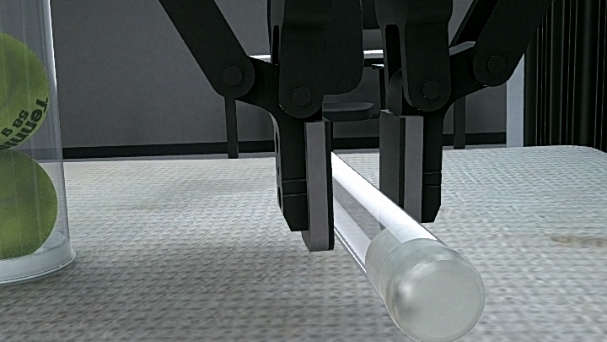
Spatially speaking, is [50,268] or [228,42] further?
[50,268]

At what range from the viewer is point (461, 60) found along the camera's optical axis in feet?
0.669

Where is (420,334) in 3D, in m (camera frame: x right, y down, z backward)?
(0.023, 0.032, -0.143)

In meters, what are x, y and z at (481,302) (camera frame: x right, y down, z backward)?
(0.035, 0.026, -0.144)

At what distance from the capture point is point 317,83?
19.4cm

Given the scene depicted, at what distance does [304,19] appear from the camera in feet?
0.613

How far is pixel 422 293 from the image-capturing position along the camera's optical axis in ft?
0.463

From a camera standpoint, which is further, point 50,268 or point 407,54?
point 50,268

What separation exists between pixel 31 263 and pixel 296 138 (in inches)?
9.31

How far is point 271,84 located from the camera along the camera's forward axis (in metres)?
0.197

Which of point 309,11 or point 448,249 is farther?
point 309,11

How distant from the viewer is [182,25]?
18.6cm

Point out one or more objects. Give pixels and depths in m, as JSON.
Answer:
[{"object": "clear test tube", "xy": [376, 227], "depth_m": 0.170}]

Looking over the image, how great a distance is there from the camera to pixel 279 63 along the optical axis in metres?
0.193

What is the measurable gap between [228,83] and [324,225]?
0.047m

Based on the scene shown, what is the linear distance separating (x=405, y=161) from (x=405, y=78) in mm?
23

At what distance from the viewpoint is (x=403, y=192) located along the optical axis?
20.4 centimetres

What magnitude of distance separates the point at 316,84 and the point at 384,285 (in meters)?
0.066
